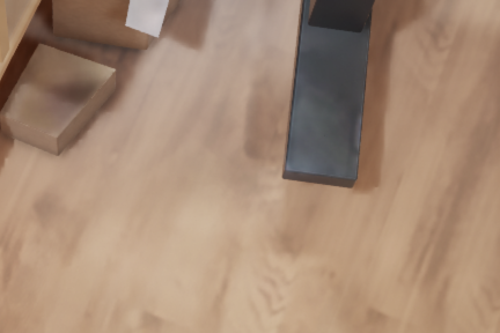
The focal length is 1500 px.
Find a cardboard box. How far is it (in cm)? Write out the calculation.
Location: (41, 109)
Opposite edges: (31, 145), (81, 57)
Size in pixels = √((81 - 31)² + (145 - 57)²) = 101 px
Real size ≈ 11.2 cm
Distance = focal length × real size / size in pixels = 1500 × 11.2 / 101 = 166.3 cm
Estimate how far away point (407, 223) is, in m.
1.680
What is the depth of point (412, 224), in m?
1.680
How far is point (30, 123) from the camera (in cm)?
162.2
